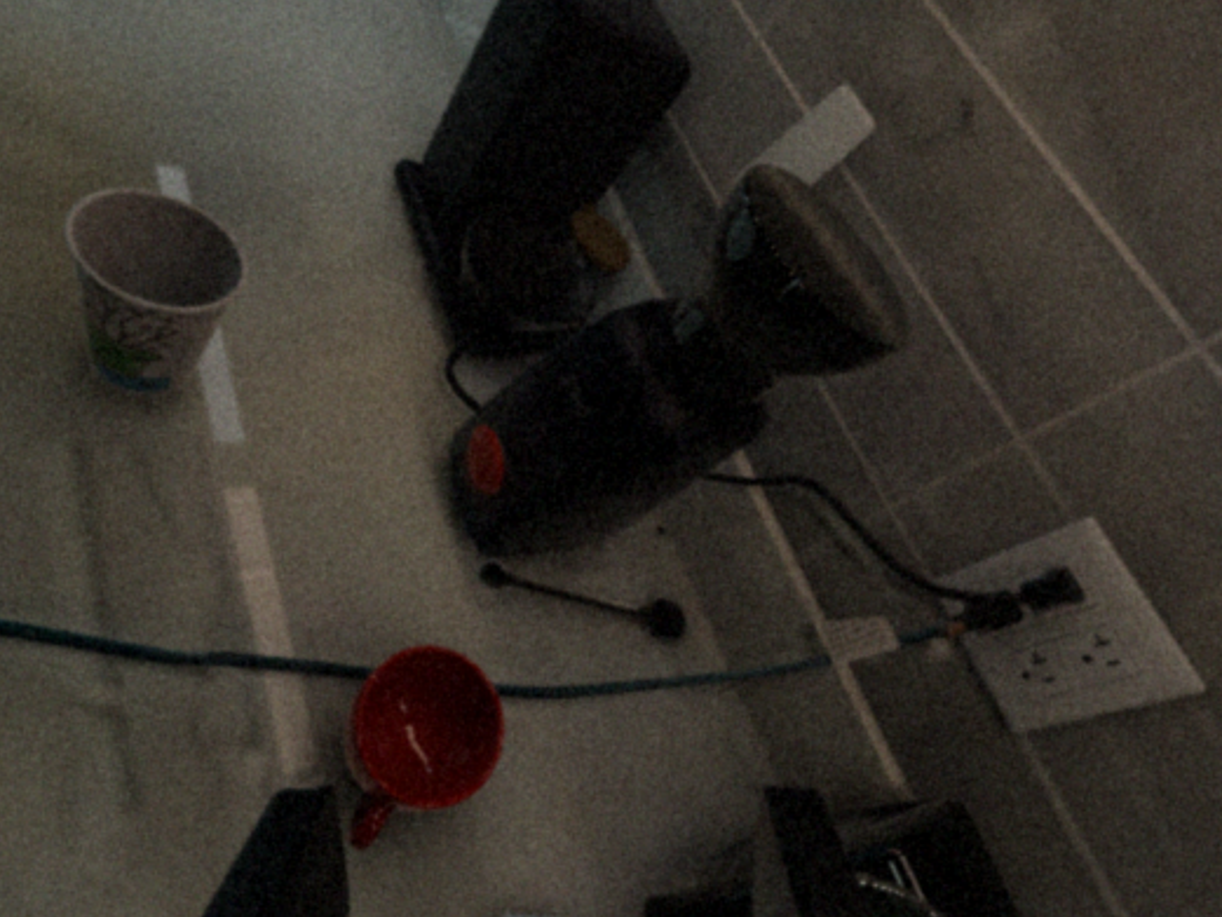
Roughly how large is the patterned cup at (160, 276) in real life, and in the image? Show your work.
Real span ≈ 12.3 cm
Edges: (143, 190), (183, 388)
Span in pixels = sqrt((183 - 143)^2 + (388 - 190)^2) = 202 px
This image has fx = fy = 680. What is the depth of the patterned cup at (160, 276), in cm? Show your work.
Depth = focal length * real span / span in pixels = 680 * 12.3 / 202 = 41.4 cm
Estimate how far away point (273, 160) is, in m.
0.63
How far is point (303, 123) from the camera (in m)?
0.67
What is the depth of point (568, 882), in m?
0.46
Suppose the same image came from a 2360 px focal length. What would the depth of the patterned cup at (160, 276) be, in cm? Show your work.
Depth = focal length * real span / span in pixels = 2360 * 12.3 / 202 = 143.7 cm
